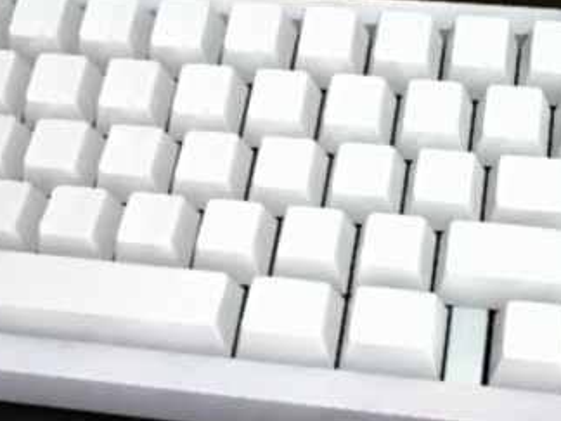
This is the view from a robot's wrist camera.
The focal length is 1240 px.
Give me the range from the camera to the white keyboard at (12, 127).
The range from the camera to the white keyboard at (12, 127) is 31.3 cm.
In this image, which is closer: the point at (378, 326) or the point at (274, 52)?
Comparing how far the point at (378, 326) and the point at (274, 52) are from the camera, the nearer is the point at (378, 326).
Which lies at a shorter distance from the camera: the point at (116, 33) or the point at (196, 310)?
Of the point at (116, 33) and the point at (196, 310), the camera is closer to the point at (196, 310).
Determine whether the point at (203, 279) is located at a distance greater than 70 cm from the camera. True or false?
False.
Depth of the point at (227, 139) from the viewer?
The z-distance from the camera to the point at (227, 139) is 30.3 cm.
